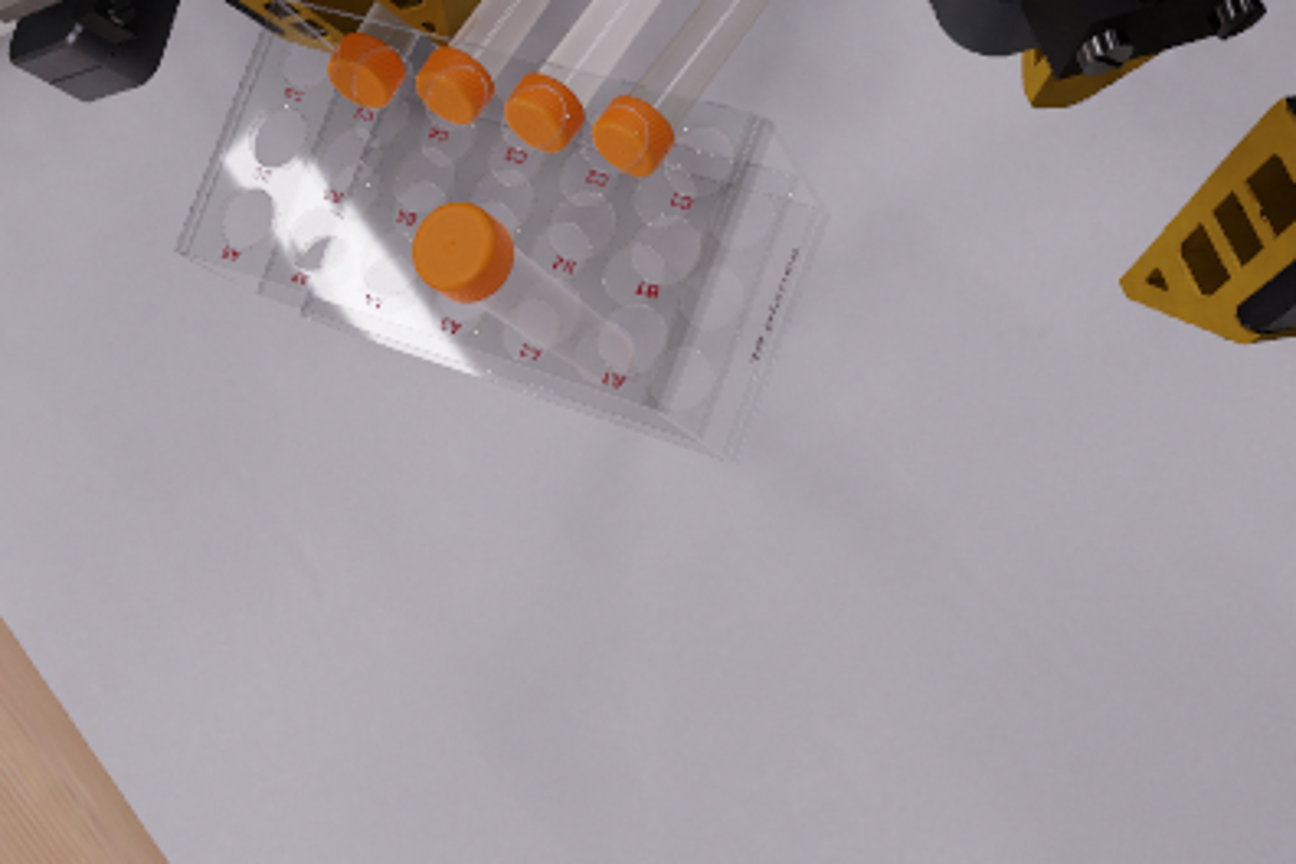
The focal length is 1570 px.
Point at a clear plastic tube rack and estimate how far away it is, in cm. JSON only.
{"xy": [721, 256], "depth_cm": 38.5}
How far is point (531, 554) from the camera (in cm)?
46.5
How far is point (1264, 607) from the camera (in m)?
0.394
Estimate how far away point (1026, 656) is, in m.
0.412
